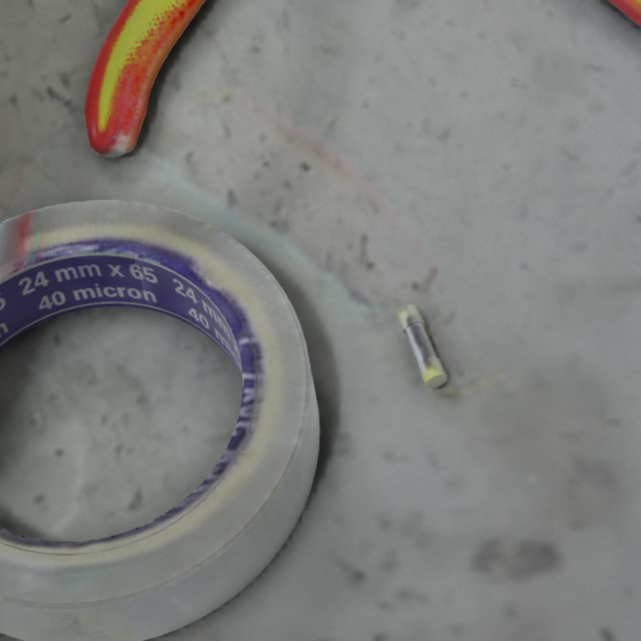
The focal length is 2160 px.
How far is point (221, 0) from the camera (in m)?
0.564
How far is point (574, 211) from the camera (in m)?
0.524
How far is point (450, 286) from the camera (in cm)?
51.7
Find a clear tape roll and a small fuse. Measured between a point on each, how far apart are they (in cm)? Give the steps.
Clear tape roll: pixel (173, 250), depth ≈ 49.7 cm
Small fuse: pixel (430, 372), depth ≈ 49.7 cm
Gap across the image ≈ 6.5 cm
Depth gap = 49.7 - 49.7 = 0.0 cm
Straight-line distance = sqrt(gap across the image^2 + depth gap^2) = sqrt(6.5^2 + 0.0^2) = 6.5 cm
